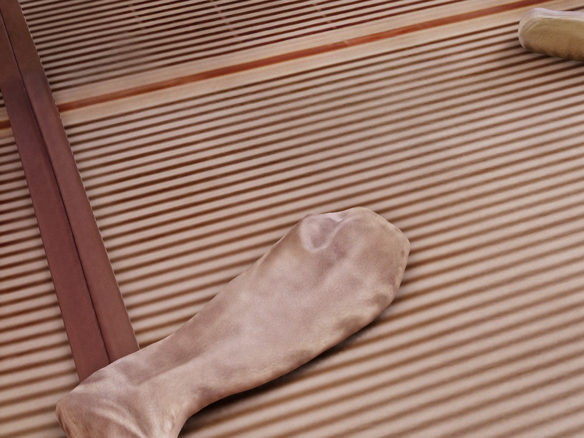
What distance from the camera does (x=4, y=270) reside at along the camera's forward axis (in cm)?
47.7

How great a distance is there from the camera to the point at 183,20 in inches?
25.48

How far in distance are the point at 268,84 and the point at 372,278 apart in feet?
0.60

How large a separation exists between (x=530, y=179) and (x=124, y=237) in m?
0.21

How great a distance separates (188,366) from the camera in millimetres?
405

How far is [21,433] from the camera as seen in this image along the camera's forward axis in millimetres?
404

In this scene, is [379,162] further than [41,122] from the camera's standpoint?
No

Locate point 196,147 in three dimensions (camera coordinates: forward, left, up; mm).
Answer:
(544, 52, 39)

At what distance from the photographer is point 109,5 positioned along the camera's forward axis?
2.183 feet

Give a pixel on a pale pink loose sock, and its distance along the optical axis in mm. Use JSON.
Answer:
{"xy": [244, 348], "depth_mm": 418}

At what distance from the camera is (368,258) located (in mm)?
457

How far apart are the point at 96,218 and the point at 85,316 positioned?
0.230 feet

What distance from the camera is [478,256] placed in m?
0.47

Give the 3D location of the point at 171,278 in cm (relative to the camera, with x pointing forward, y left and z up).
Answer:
(46.8, 5.6, -2.8)

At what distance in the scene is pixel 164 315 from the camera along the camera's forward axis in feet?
1.48

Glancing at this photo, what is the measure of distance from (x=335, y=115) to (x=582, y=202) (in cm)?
14.5

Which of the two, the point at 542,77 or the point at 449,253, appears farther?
the point at 542,77

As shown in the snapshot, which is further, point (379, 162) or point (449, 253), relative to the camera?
point (379, 162)
